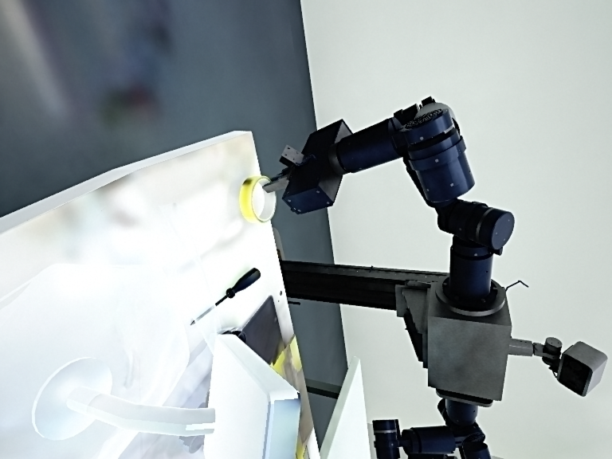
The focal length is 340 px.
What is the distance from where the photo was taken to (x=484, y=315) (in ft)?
2.84

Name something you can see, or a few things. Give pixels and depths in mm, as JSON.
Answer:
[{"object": "black screwdriver", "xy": [241, 282], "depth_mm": 642}, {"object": "yellow tape roll", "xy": [247, 202], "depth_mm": 582}]

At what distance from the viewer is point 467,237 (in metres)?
0.83

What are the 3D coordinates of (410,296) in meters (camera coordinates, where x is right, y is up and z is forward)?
(0.355, -0.226, 1.138)

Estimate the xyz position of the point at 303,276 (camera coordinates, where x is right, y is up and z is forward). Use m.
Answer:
(-0.011, -0.190, 1.368)

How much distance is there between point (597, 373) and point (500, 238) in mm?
435

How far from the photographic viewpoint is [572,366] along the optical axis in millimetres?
852

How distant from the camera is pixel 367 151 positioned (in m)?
0.47

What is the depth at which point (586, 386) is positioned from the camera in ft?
2.77

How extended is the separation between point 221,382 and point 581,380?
0.94 m

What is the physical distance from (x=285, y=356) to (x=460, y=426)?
736 millimetres

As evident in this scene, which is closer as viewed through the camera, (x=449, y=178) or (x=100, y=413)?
(x=100, y=413)

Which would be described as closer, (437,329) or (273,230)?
(437,329)

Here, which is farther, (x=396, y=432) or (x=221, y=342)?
(x=396, y=432)

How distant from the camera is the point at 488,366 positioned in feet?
3.08

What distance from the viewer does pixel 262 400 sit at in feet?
0.83

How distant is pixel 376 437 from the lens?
107.3 cm

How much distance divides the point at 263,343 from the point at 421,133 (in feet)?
1.83
